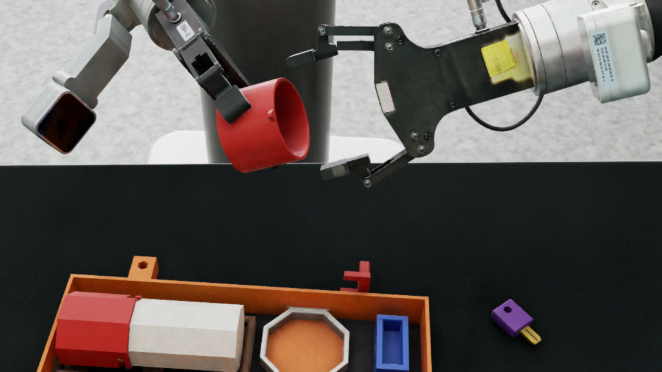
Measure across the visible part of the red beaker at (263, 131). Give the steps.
Actual size ≈ 5.5 cm
Endpoints: (252, 85), (273, 166)
Apparent size = √((273 − 252)² + (166 − 85)²) = 84 px
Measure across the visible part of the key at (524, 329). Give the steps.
Actual size ≈ 4.1 cm
Endpoints: (499, 306), (538, 342)
Apparent size = √((538 − 499)² + (342 − 306)²) = 53 px
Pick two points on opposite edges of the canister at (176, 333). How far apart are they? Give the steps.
Actual size ≈ 8.1 cm
Endpoints: (129, 331), (243, 338)
Apparent size = √((243 − 129)² + (338 − 331)²) = 114 px
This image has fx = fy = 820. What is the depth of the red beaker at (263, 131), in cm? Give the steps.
Depth = focal length × actual size ÷ apparent size = 820 × 5.5 ÷ 84 = 53.7 cm
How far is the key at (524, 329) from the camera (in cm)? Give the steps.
Depth = focal length × actual size ÷ apparent size = 820 × 4.1 ÷ 53 = 63.4 cm
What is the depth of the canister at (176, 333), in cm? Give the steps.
Depth = focal length × actual size ÷ apparent size = 820 × 8.1 ÷ 114 = 58.3 cm
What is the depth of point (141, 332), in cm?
57.7
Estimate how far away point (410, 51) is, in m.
0.522
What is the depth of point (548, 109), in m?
2.017
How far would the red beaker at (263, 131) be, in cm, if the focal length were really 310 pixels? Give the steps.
Depth = focal length × actual size ÷ apparent size = 310 × 5.5 ÷ 84 = 20.3 cm
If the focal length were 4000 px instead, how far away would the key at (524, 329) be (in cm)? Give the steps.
Depth = focal length × actual size ÷ apparent size = 4000 × 4.1 ÷ 53 = 309.4 cm
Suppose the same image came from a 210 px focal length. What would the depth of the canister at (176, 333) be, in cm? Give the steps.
Depth = focal length × actual size ÷ apparent size = 210 × 8.1 ÷ 114 = 14.9 cm
